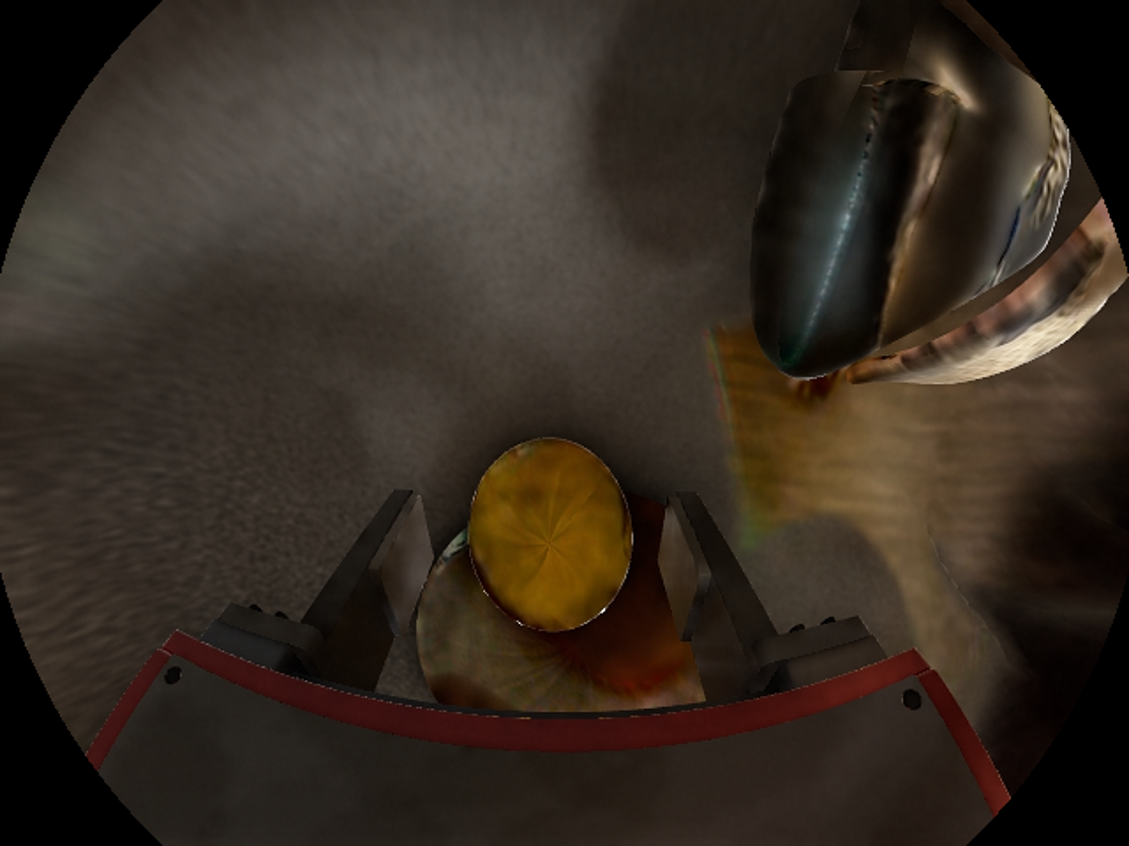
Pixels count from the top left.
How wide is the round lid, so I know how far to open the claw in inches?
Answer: 2.4 inches
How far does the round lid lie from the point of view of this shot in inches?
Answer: 5.7 inches
